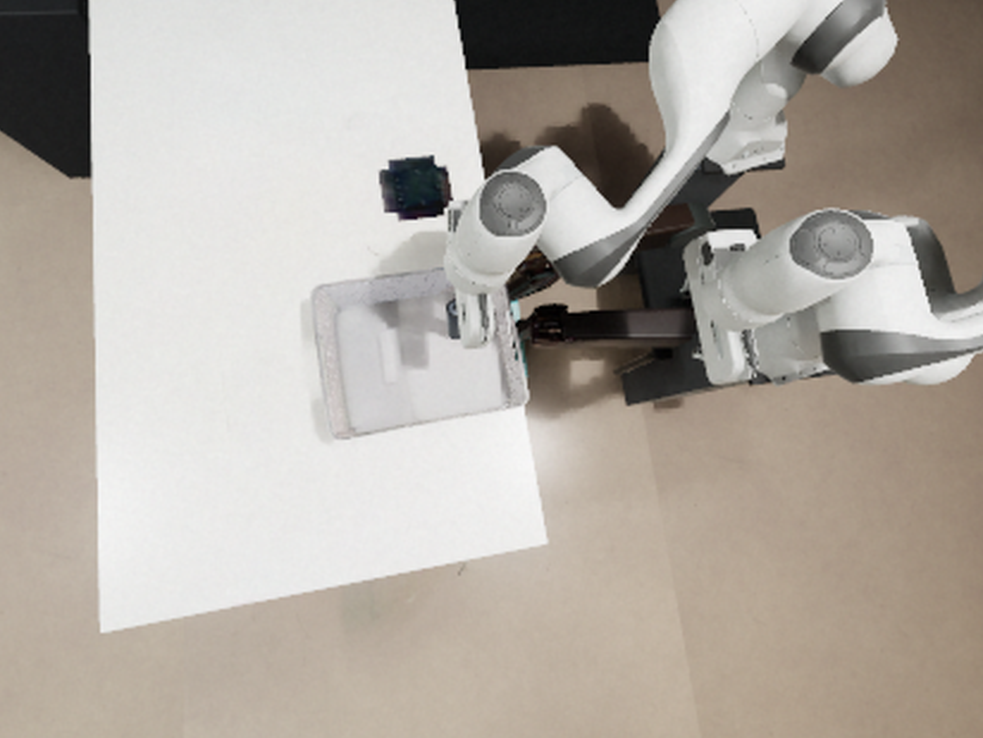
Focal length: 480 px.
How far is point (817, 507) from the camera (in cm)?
177.6
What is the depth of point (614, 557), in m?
1.68
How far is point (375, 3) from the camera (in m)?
1.14
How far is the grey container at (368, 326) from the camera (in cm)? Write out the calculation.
Physical size: about 29.7 cm
Edge pixels: (402, 272), (430, 422)
Size in the image = sqrt((430 - 402)^2 + (422 - 272)^2) = 153 px
Distance = focal length * physical size / size in the image = 480 * 29.7 / 153 = 93.2 cm
